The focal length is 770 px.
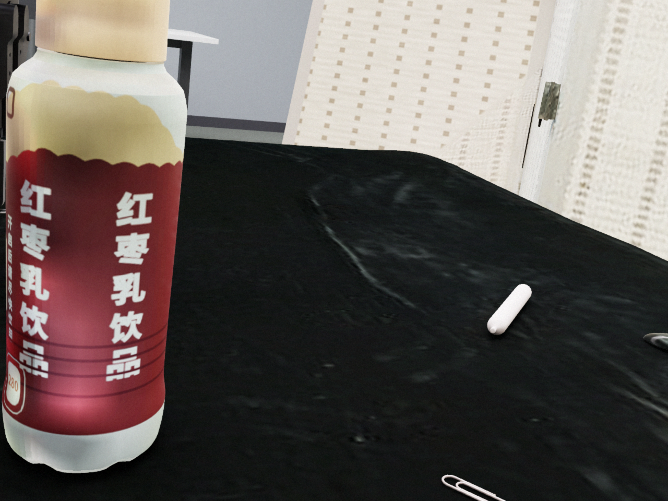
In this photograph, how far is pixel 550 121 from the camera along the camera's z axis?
0.93 metres

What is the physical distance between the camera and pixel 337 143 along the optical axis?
4.895ft

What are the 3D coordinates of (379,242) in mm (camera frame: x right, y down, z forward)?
(36, -6, 616)

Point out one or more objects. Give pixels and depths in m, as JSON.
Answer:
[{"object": "paper clip", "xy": [462, 491], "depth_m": 0.288}, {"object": "white cylinder", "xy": [494, 327], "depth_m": 0.442}]

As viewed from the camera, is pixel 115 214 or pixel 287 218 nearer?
pixel 115 214

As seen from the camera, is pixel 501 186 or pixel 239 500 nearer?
pixel 239 500

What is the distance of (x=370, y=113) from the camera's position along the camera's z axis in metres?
1.45

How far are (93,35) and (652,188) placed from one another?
2.434 feet

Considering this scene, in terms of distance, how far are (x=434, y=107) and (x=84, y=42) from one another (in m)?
1.22

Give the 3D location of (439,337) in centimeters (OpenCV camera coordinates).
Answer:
(6.0, 4.9, 43.7)

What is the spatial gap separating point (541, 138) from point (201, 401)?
2.633ft

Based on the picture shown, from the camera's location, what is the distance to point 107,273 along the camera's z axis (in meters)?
0.25

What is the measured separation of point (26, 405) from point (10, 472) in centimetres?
2.6

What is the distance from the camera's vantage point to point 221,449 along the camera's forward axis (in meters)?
0.30

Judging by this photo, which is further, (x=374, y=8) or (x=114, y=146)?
(x=374, y=8)

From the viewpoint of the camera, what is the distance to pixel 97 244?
0.794 ft

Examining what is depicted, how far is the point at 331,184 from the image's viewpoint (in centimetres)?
81.4

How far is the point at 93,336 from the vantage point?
9.91 inches
